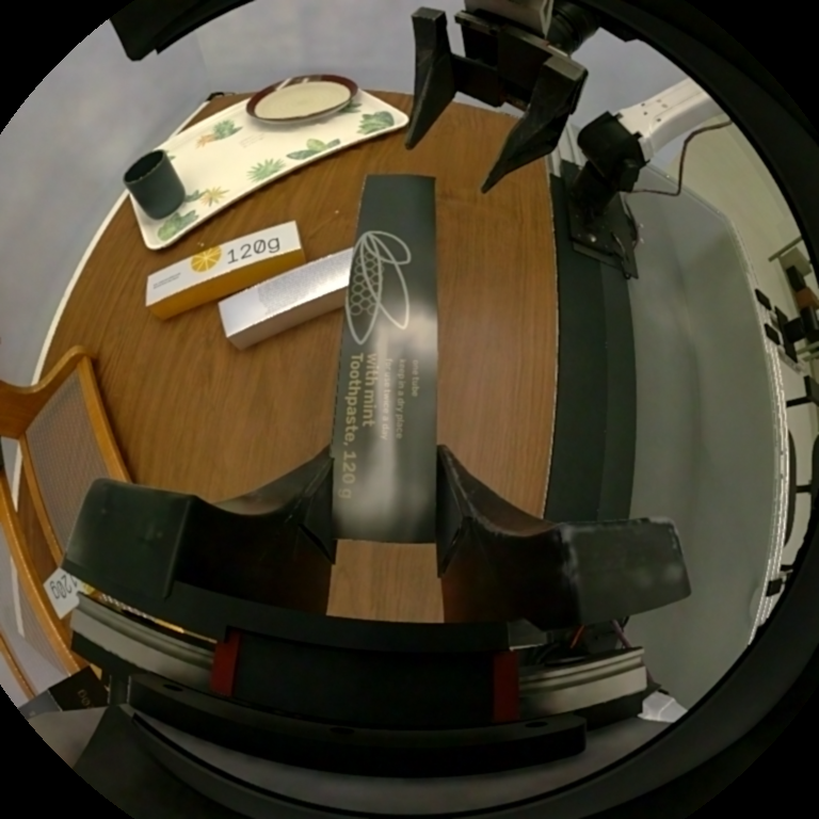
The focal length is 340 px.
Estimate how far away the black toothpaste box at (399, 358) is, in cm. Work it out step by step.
Real span ~ 3.7 cm
Edge pixels: (339, 358), (438, 359)
Span in pixels = sqrt((438 - 339)**2 + (359 - 358)**2) = 99 px
Distance = focal length * real span / span in pixels = 340 * 3.7 / 99 = 12.7 cm
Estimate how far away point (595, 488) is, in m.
0.317
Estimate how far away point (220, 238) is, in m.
0.348
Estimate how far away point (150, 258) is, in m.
0.335
